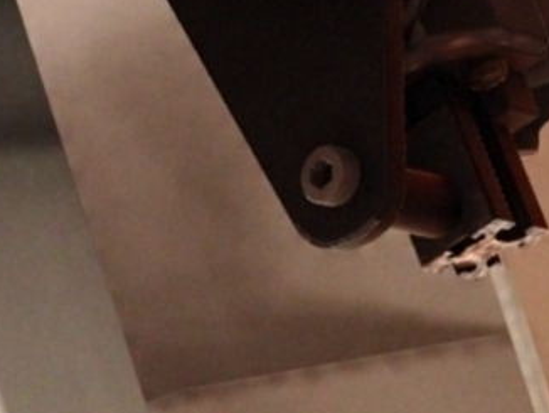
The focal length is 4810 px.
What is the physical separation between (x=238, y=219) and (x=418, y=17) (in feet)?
2.001

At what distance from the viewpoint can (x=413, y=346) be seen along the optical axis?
41.77 inches

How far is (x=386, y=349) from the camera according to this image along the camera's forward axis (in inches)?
41.90

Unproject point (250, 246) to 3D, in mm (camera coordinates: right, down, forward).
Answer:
(-5, 9, 1080)

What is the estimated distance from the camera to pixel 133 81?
1.092 meters

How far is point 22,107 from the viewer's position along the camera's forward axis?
72.7 cm

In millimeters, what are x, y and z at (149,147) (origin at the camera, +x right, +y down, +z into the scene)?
(-28, -13, 1091)

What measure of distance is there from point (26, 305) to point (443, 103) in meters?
0.239

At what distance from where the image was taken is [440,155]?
0.477m

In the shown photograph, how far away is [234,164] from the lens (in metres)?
1.081

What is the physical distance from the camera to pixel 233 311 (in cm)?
108.3

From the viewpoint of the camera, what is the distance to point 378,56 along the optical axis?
46.1cm

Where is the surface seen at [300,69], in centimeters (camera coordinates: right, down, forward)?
(0.3, -1.3, 46.6)

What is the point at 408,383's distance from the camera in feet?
3.248
